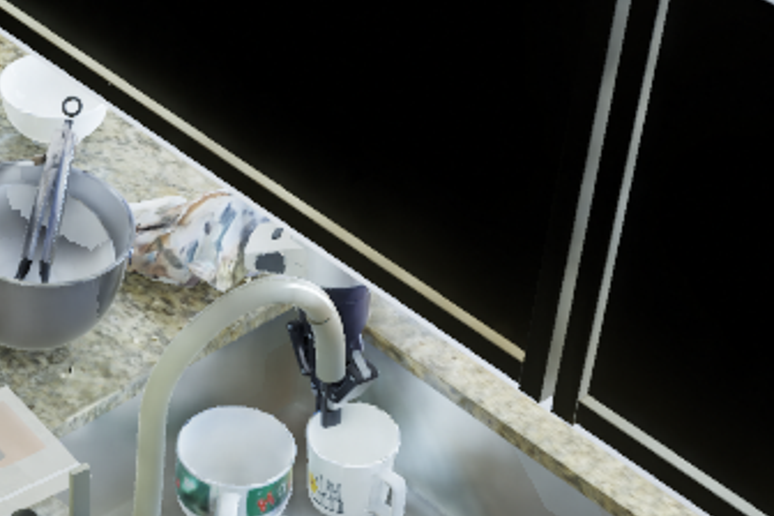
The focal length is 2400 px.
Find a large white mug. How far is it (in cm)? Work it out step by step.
Location: (224, 450)
Edges: (181, 504), (290, 431)
Size in the image = sqrt((290 - 181)^2 + (504 - 431)^2) = 131 px
Real size: about 13.2 cm
Depth = focal length * real size / size in the image = 2400 * 13.2 / 131 = 241.8 cm
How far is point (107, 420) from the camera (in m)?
2.340
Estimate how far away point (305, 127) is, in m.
1.531
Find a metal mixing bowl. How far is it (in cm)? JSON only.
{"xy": [72, 309], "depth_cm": 227.9}
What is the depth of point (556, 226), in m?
1.380
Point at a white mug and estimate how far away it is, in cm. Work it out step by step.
Location: (365, 438)
Edges: (308, 464), (393, 460)
Size in the image = sqrt((393 - 308)^2 + (464 - 460)^2) = 85 px
Real size: about 8.5 cm
Depth = focal length * real size / size in the image = 2400 * 8.5 / 85 = 240.0 cm
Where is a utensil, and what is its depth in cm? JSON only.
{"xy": [61, 137], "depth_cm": 237.1}
